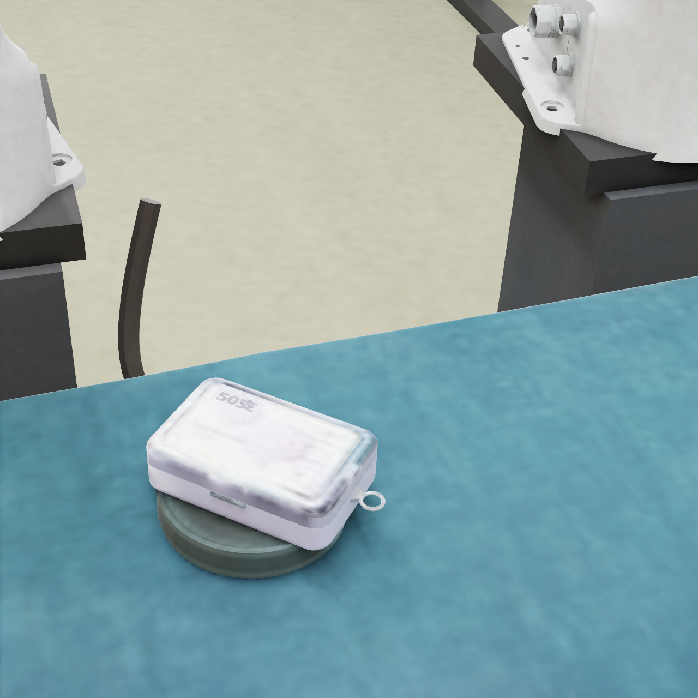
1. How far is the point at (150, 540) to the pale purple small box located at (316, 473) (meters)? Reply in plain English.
Looks like 0.086 meters.
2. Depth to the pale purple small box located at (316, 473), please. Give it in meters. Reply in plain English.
It's about 0.538 meters away.
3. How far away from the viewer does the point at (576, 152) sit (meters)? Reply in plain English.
Maybe 0.822 meters.
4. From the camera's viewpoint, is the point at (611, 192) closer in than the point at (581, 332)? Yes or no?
no
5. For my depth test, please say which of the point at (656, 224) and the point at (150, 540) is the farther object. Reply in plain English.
Farther: the point at (656, 224)
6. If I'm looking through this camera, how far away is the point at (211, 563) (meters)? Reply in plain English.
Estimated at 0.542 meters.
